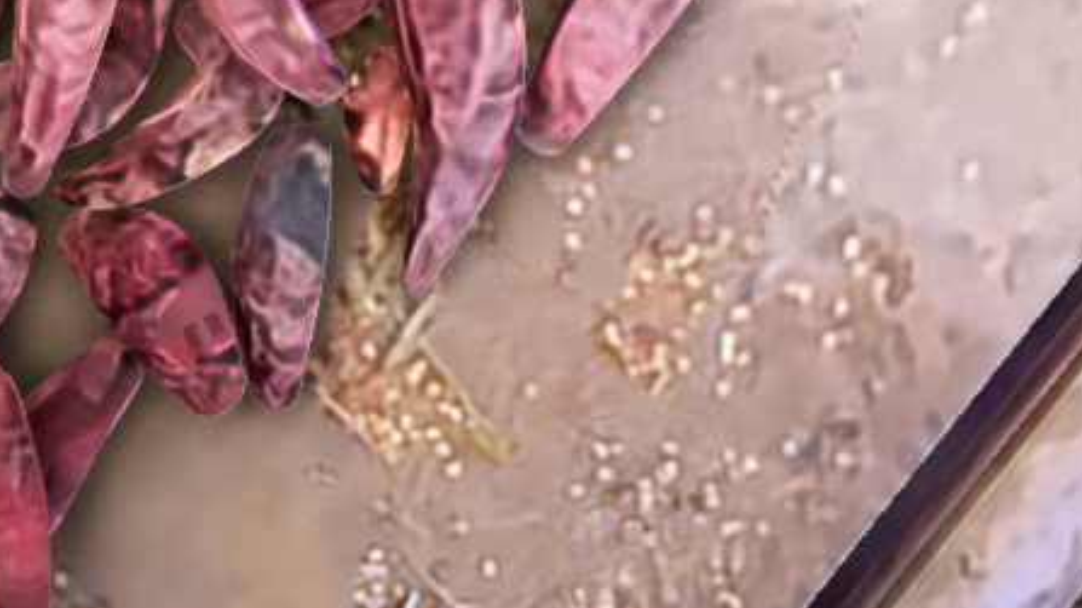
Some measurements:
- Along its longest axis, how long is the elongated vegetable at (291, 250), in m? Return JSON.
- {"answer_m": 0.068}
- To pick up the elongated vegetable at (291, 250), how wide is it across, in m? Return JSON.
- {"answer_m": 0.023}
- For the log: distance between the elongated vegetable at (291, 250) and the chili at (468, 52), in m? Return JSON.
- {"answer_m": 0.064}
